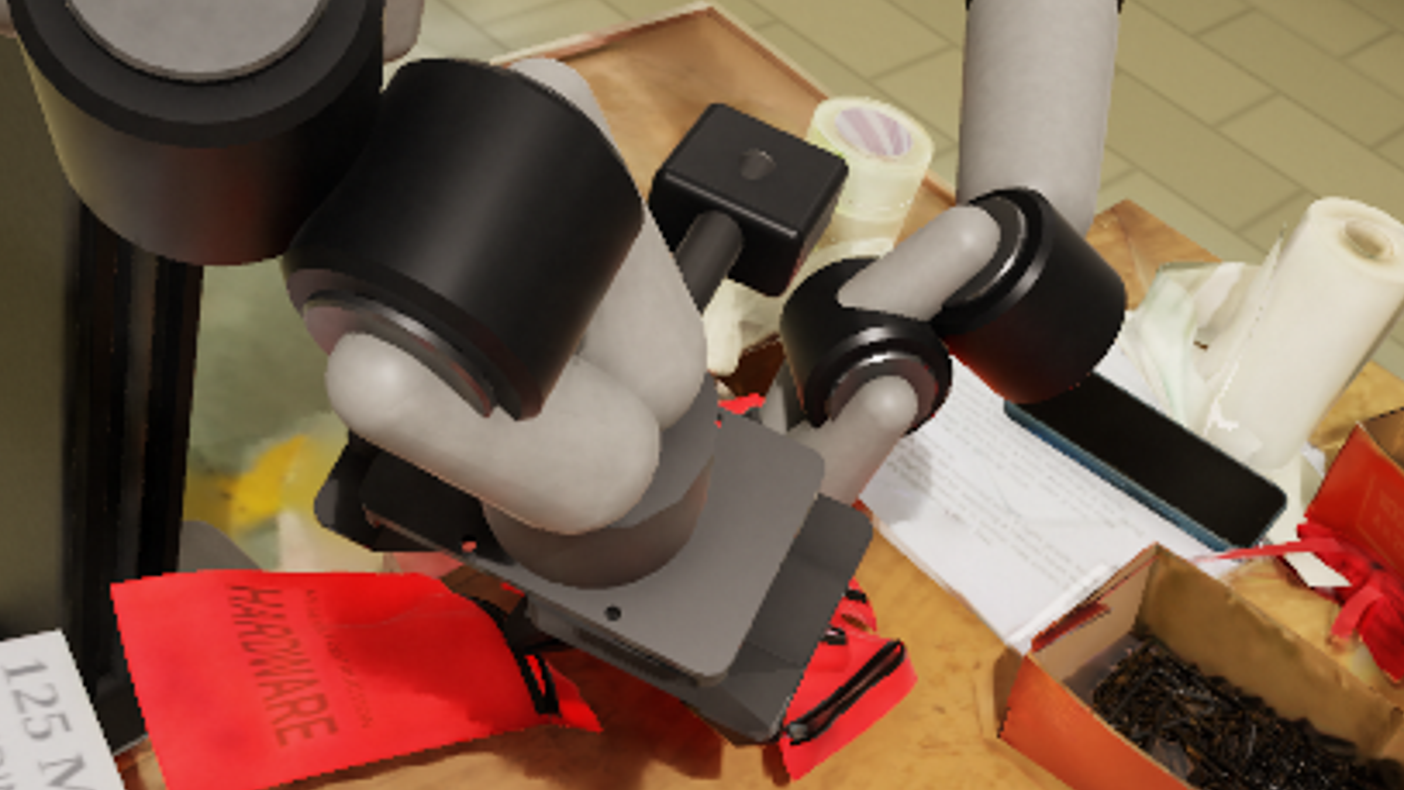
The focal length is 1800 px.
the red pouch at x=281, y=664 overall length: 156 millimeters
